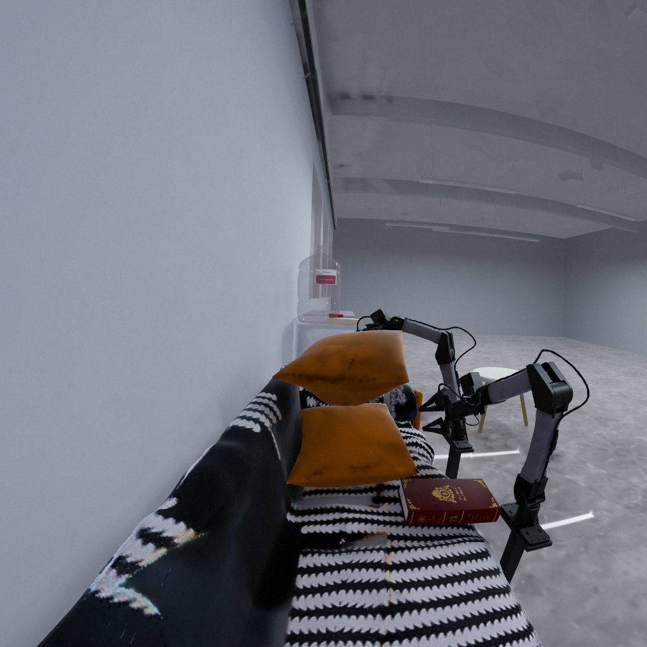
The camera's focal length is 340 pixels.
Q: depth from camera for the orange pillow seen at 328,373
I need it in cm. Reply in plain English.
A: It's about 94.6 cm away.
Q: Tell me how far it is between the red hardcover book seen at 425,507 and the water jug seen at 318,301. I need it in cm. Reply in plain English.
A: Close to 141.2 cm.
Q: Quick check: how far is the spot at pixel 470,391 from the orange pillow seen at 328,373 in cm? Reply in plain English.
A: About 45.3 cm, straight-line.
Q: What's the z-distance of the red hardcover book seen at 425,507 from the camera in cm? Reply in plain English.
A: It's about 79.5 cm away.
